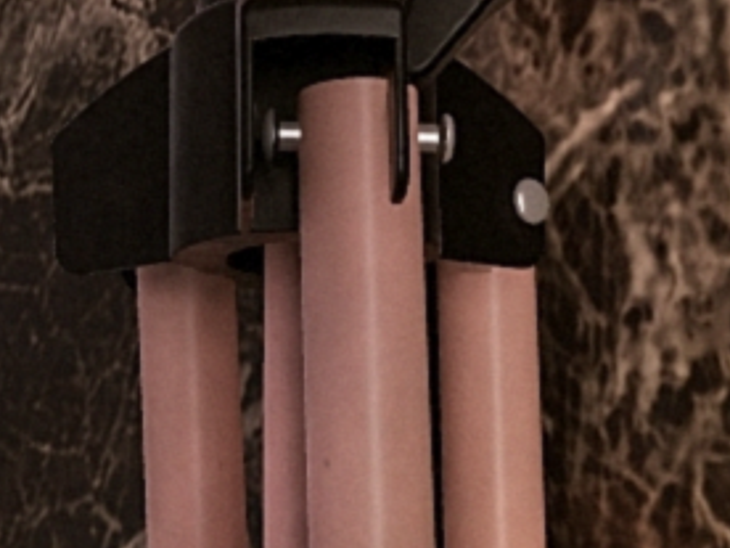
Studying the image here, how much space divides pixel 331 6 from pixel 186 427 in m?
0.058

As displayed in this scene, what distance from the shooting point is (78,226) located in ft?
0.516

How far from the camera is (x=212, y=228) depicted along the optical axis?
0.458 feet

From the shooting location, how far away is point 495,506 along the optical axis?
0.157m

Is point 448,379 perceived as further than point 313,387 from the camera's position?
Yes

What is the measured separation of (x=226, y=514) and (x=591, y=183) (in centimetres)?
6.9

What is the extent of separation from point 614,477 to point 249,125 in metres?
0.080

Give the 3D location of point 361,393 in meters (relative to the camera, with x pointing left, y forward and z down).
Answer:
(0.000, 0.124, 0.012)

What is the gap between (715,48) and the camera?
175mm

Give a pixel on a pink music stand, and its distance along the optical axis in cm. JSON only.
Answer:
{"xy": [297, 54], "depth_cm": 14.1}

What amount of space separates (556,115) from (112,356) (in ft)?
0.293

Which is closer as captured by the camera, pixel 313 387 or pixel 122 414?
pixel 313 387

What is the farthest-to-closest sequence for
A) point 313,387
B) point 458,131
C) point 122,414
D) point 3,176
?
point 3,176 → point 122,414 → point 458,131 → point 313,387

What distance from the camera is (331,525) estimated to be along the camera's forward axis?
4.86 inches

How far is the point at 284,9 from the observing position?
12.3 centimetres

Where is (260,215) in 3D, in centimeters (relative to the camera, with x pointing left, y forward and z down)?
(1.1, 13.8, -0.6)

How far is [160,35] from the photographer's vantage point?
0.228m

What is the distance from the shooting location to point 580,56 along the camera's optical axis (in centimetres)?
18.5
